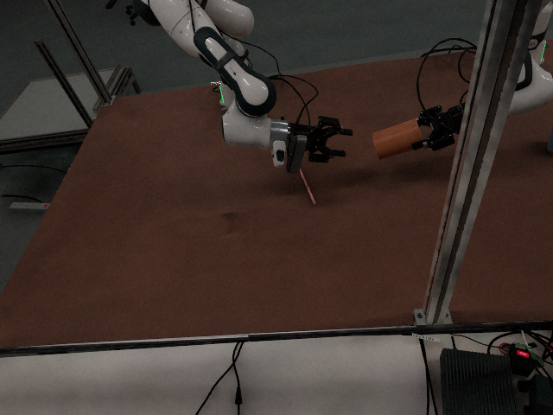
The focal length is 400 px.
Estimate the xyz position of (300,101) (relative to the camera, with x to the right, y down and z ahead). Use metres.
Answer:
(0.097, -0.430, 1.635)

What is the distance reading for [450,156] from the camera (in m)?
1.292

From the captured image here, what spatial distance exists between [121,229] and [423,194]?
96.4 cm

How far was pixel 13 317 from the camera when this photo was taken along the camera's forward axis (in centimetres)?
115.9

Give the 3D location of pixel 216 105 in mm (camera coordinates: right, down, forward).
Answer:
(-256, -433, 1718)

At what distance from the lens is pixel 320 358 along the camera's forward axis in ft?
3.103

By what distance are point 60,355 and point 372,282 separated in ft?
2.778

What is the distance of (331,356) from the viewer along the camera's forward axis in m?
0.944

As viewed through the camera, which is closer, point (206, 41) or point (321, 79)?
point (206, 41)

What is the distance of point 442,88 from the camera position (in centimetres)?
153.3

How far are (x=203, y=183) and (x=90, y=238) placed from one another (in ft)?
1.343

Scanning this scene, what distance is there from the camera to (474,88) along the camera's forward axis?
0.502 meters

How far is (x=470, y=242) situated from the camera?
1.070 metres

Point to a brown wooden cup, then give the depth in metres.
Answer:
(383, 143), 1.129 metres

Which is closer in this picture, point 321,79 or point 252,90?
point 252,90

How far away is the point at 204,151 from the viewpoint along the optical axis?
59.94 inches

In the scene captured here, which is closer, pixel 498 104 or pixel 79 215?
pixel 498 104

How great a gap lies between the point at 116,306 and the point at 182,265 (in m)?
0.210
